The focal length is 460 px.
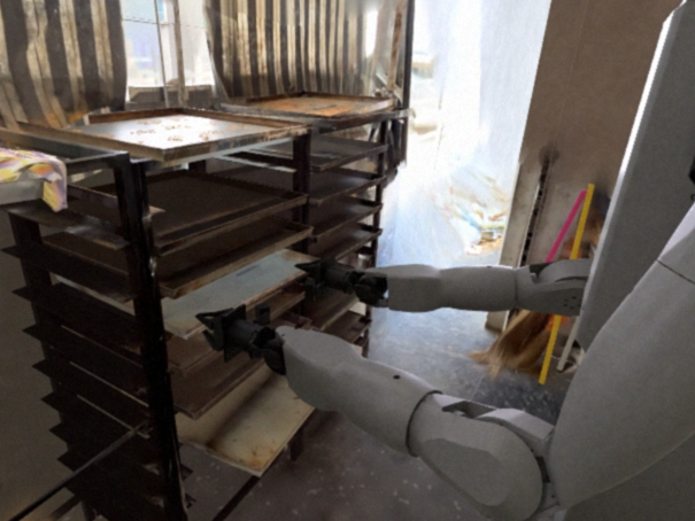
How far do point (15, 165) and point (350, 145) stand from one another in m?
1.260

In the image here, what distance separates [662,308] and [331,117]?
3.139ft

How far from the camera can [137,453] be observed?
3.259 ft

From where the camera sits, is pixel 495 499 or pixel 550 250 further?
pixel 550 250

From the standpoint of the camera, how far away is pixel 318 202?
49.72 inches

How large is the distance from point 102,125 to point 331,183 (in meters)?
0.730

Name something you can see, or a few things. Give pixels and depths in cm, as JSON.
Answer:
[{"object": "metal tray rack", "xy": [116, 492], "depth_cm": 112.9}, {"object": "metal baking tray", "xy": [151, 125], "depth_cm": 109.5}]

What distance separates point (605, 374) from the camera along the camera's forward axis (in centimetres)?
44.0

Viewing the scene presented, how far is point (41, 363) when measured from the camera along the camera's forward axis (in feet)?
3.587

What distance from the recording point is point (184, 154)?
2.584 feet

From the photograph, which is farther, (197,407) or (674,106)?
(197,407)

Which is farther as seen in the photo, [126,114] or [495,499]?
[126,114]

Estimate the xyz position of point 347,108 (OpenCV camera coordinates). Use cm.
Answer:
(-0.3, -49.8, 148.6)

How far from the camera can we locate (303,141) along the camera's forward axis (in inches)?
45.84

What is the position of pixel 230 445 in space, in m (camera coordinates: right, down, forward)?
(-0.268, 0.421, 1.033)

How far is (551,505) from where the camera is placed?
49.1 centimetres

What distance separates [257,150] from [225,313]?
74.3cm

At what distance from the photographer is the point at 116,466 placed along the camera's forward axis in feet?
3.542
